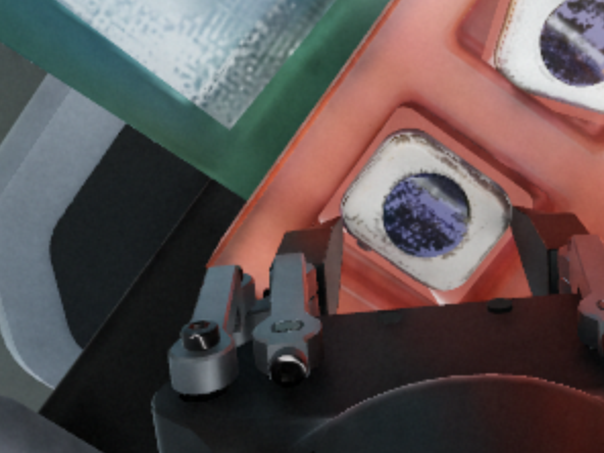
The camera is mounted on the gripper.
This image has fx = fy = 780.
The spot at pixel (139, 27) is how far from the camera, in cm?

24.4 centimetres from the camera.

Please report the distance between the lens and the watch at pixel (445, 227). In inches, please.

Looks like 8.9 inches.

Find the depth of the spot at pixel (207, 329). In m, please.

0.123 metres.

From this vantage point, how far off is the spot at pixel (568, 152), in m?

Roughly 0.216 metres from the viewpoint.

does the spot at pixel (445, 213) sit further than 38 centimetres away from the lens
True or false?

false

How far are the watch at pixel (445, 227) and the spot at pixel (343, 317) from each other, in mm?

89 millimetres or so.

